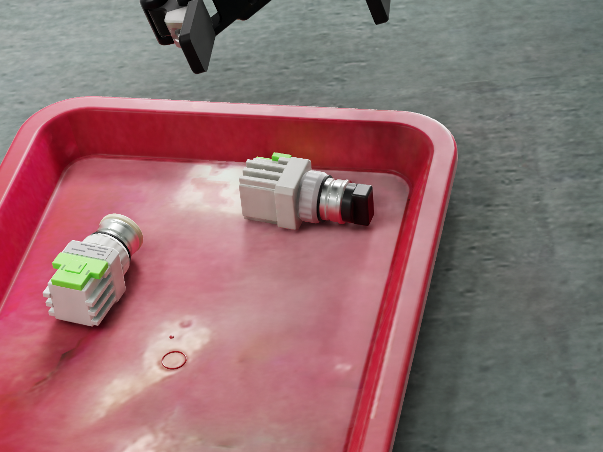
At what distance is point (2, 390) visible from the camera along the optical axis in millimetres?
950

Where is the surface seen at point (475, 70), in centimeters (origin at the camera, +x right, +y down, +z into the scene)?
(10.5, -9.4, 112.8)

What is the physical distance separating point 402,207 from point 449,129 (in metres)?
0.08

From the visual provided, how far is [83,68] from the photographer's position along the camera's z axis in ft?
3.84

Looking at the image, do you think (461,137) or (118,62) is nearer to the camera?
(461,137)

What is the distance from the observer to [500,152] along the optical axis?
1.06 metres

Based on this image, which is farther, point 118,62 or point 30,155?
point 118,62

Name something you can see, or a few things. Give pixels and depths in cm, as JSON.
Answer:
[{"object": "white switch", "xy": [273, 187], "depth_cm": 101.0}]

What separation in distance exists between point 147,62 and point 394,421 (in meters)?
0.38

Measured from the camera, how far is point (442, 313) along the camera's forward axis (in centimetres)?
96.8

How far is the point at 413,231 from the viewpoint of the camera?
0.98 metres

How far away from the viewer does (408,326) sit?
0.92 m

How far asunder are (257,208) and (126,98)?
12.2 centimetres

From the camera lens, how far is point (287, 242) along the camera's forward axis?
3.336ft

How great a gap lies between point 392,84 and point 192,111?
0.423 ft

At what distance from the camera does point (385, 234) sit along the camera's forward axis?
1.01 meters

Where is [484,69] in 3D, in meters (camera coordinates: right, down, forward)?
(0.111, -0.095, 1.128)

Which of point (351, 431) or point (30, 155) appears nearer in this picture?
point (351, 431)
